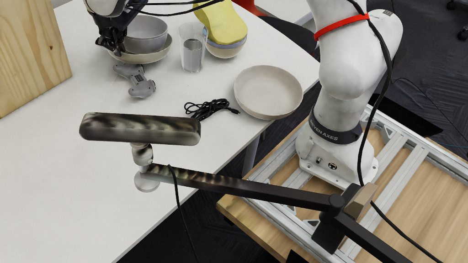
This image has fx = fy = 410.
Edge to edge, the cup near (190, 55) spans 0.3 feet.
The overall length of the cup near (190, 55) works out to 0.5 feet.
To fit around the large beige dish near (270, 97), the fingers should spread 0.7 feet.
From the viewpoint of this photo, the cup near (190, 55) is 4.2 feet away.
